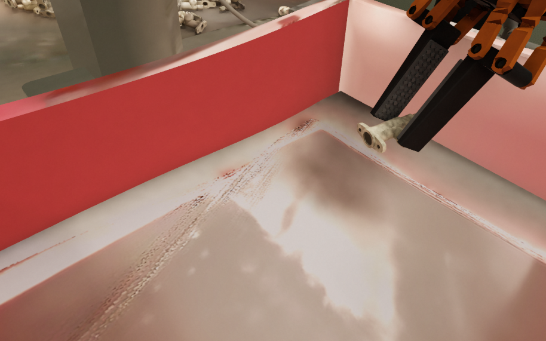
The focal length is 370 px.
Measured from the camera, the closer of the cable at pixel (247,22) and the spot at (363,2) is the spot at (363,2).
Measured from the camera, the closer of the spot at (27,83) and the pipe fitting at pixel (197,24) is the spot at (27,83).
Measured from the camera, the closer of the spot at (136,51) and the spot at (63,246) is the spot at (63,246).
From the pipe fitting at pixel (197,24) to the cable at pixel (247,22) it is twenty-six centimetres.
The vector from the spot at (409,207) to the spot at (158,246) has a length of twenty-two centimetres.
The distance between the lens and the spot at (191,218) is thirty-two centimetres.
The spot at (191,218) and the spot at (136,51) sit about twenty-two centimetres from each other.
